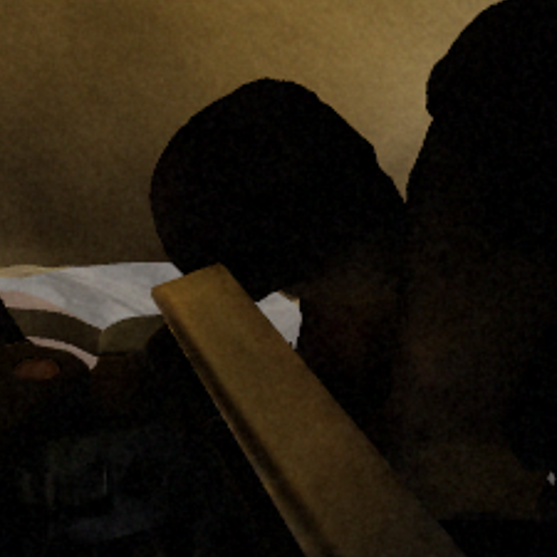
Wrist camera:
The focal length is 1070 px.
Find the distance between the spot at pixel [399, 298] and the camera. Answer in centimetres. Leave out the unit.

15

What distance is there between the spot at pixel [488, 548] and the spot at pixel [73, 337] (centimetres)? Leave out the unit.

31

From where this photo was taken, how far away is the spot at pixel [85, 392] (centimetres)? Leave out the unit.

12

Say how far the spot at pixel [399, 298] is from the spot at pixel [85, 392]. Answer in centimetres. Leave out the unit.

5

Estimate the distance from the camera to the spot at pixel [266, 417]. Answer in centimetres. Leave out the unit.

10

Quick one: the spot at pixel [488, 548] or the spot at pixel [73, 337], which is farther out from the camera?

spot at pixel [73, 337]

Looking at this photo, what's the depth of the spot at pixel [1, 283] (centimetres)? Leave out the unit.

34

